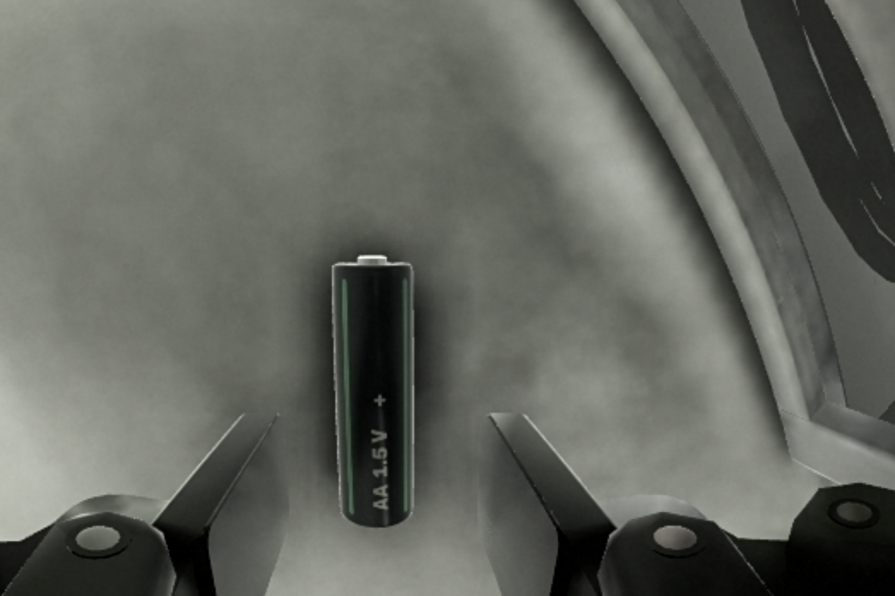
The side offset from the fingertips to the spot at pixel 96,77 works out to 6.4 cm left.
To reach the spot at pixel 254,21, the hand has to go left.
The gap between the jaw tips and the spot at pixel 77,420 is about 7.3 cm.
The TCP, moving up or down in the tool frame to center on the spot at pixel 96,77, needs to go 7.5 cm up.
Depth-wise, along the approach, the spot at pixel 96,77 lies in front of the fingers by 1.7 cm.
